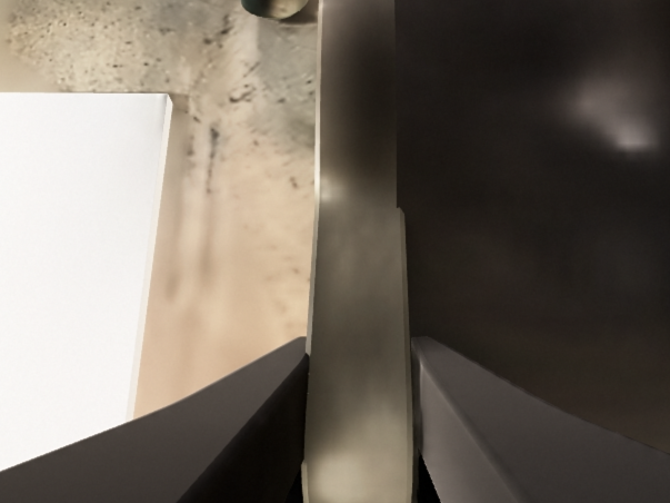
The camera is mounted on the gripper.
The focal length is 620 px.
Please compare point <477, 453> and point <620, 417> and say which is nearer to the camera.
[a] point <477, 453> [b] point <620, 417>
[a]
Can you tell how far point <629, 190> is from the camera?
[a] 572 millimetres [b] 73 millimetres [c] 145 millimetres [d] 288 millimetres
[b]
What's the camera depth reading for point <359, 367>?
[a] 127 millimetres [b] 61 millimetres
[b]
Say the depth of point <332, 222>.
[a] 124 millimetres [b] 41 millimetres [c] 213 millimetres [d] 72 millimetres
[d]
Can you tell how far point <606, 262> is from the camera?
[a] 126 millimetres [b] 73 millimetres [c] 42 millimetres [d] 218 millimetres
[b]
